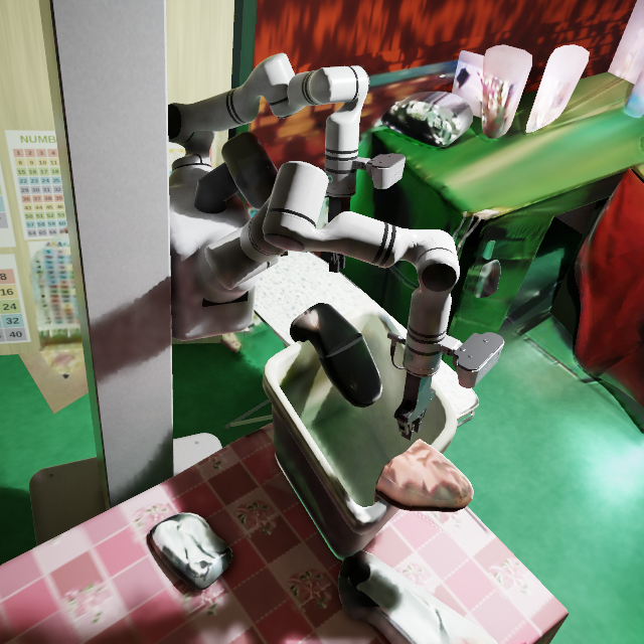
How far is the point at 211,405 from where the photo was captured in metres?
2.580

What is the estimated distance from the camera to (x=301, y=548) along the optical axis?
1.392 m

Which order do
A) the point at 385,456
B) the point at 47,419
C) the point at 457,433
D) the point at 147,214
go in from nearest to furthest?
the point at 147,214, the point at 385,456, the point at 47,419, the point at 457,433

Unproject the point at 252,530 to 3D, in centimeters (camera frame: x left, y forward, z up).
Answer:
(13.8, 140.5, -41.2)

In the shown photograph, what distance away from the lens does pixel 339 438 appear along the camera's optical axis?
5.162 ft

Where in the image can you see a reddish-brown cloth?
(425, 491)

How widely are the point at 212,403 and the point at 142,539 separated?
1229 mm

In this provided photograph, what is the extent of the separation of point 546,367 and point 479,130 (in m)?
1.011

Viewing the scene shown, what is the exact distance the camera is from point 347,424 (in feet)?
5.258

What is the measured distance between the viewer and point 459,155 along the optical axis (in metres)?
2.544

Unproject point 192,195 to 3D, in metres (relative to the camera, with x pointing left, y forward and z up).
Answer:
(0.252, 1.388, 0.246)

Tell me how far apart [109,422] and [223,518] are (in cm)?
31.9

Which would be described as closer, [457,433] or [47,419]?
[47,419]

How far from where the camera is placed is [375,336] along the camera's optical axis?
4.843 feet

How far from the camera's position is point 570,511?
2421 mm

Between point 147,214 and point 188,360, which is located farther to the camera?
point 188,360

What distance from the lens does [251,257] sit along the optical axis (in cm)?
108.4

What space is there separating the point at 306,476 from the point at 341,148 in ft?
1.994
